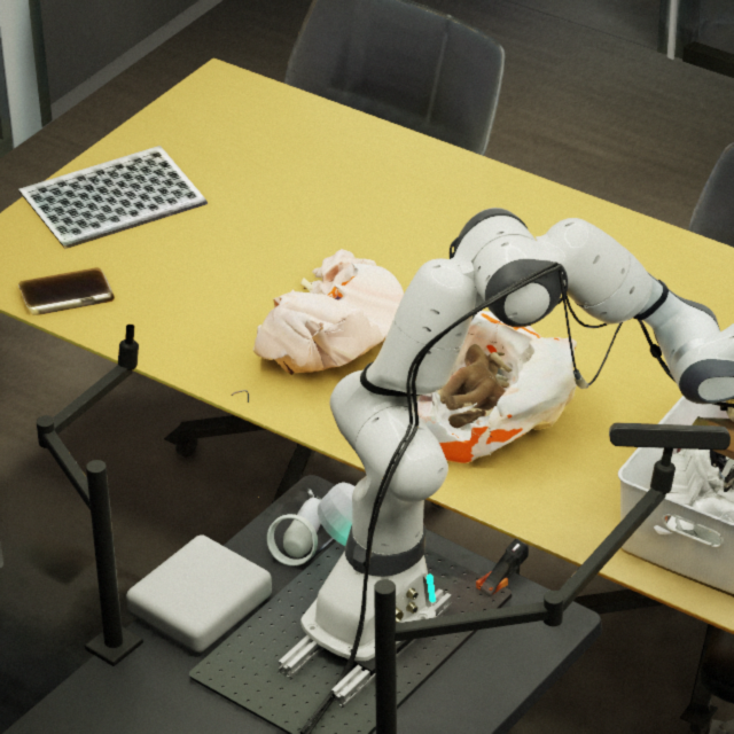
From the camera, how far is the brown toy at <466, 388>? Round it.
4.5 m
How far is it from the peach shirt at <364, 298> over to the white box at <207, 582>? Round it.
0.8 m
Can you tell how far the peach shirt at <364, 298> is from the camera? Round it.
4.7 m
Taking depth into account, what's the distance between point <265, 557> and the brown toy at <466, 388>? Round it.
0.5 m
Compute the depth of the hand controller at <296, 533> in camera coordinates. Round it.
4.3 m
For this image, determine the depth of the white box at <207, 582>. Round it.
4.2 m
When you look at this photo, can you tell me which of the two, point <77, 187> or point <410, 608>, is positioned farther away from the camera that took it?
Point <77, 187>
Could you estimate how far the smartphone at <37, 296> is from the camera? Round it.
4.8 m
